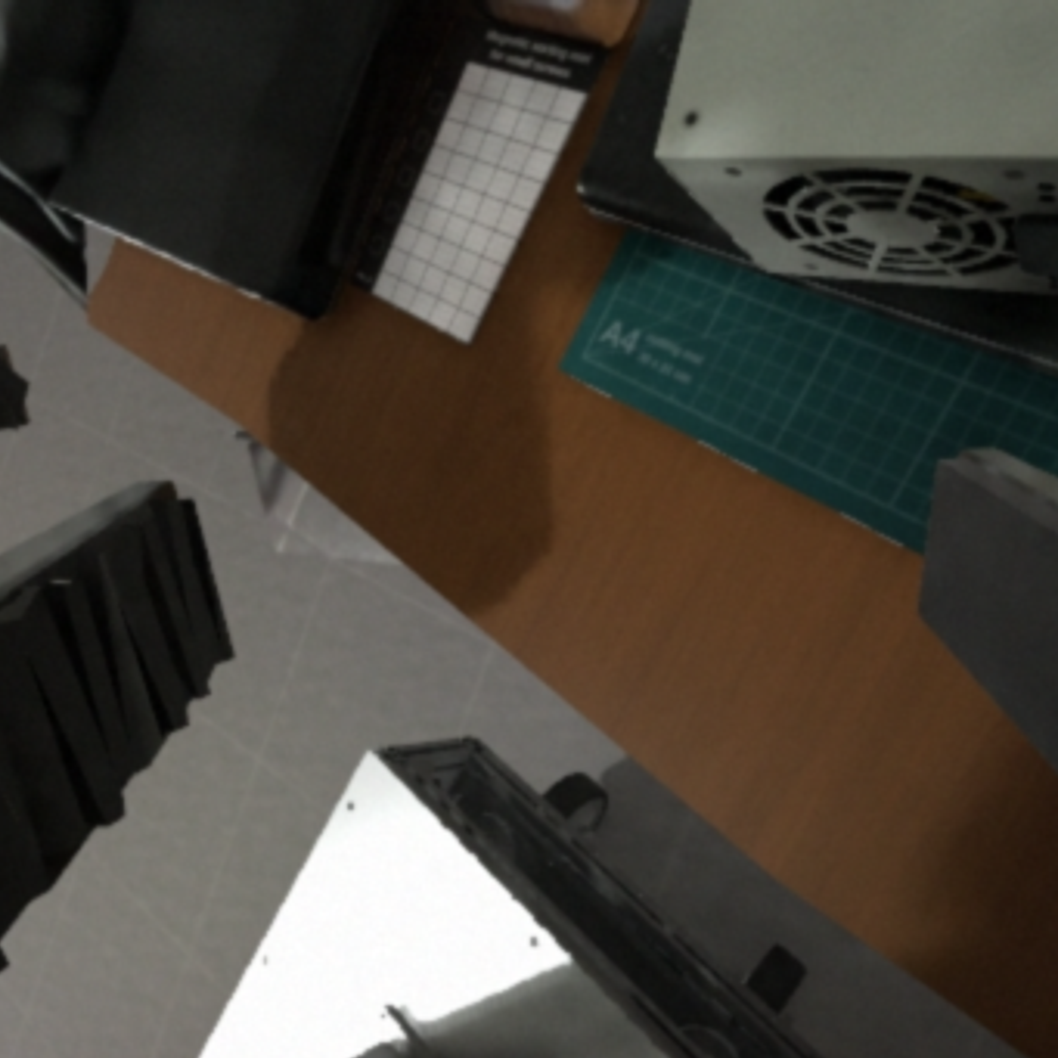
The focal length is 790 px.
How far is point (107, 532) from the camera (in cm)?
6.9
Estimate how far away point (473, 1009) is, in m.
0.712
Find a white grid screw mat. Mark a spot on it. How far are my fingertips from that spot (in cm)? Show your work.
Where the fingertips would meet: at (579, 554), depth ≈ 8.8 cm
White grid screw mat: at (448, 240), depth ≈ 39.9 cm
Forward = object depth − fingertip depth = 39.9 − 8.8 = 31.1 cm
Right of the fingertips ≈ -8.3 cm
Down from the fingertips ≈ -16.0 cm
Straight-line distance = √(forward² + right² + down²) = √(31.1² + (-8.3)² + (-16.0)²) = 35.9 cm
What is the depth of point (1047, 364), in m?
0.256
